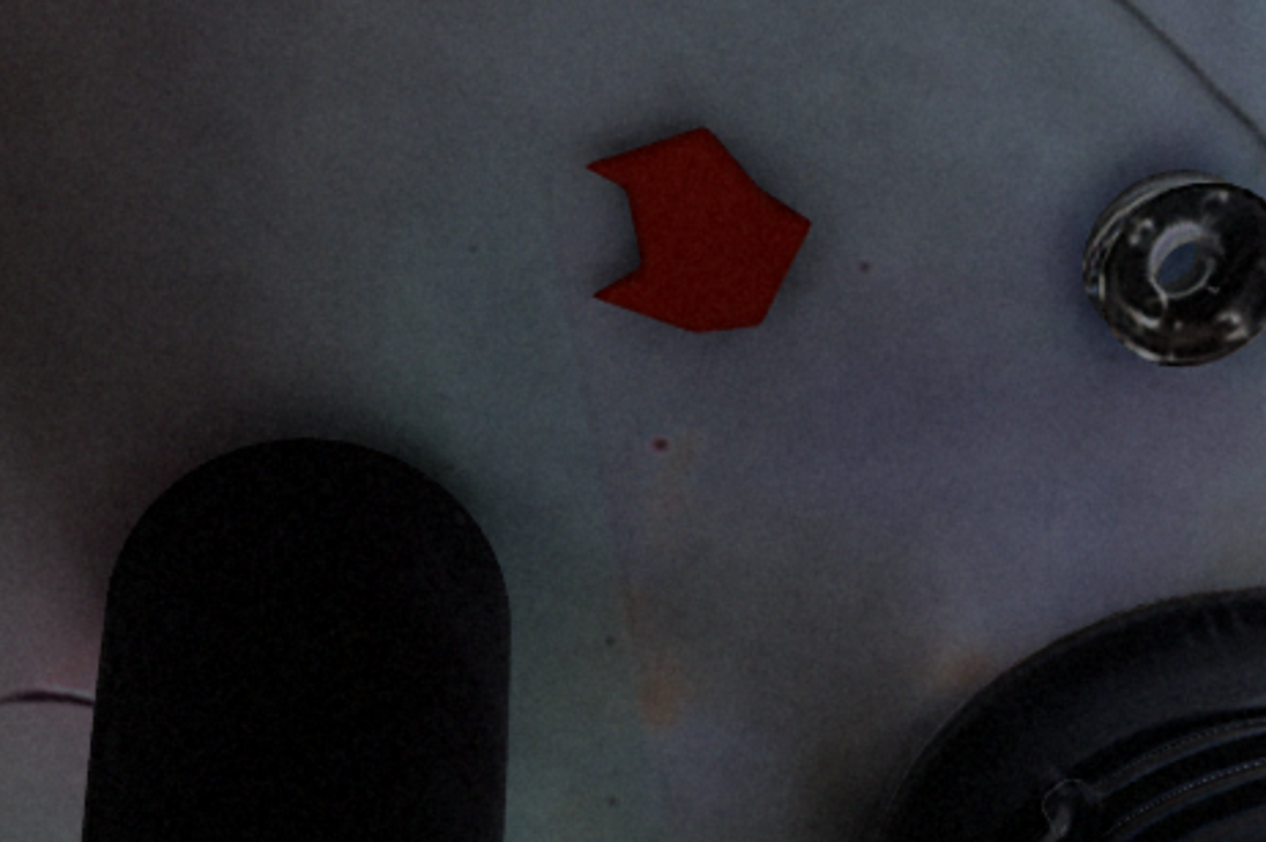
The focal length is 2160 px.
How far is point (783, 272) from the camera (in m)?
0.258
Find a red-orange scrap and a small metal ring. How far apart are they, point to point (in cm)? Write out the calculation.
Red-orange scrap: at (695, 211), depth ≈ 25.5 cm
Small metal ring: at (1223, 304), depth ≈ 25.4 cm
Offset across the image ≈ 6.3 cm
Depth offset = 25.5 − 25.4 = 0.1 cm
Straight-line distance = √(offset across the image² + depth offset²) = √(6.3² + 0.1²) = 6.3 cm
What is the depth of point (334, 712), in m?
0.207
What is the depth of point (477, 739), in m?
0.222
